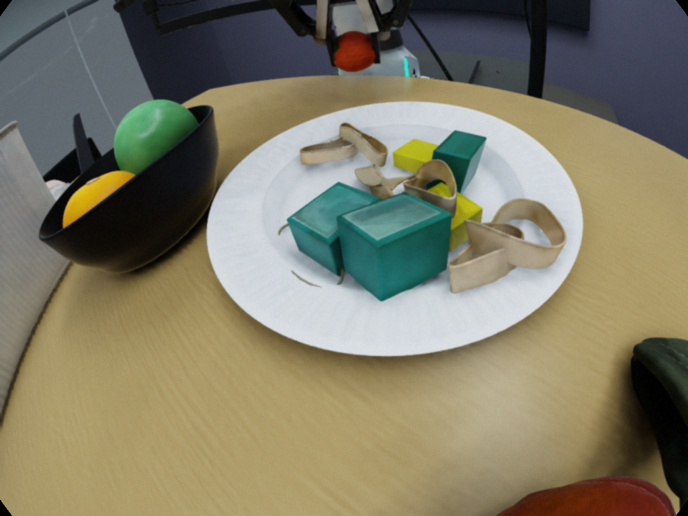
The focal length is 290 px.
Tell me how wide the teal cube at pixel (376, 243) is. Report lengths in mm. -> 49
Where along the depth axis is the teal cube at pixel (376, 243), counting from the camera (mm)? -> 97
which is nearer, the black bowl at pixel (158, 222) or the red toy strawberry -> black bowl
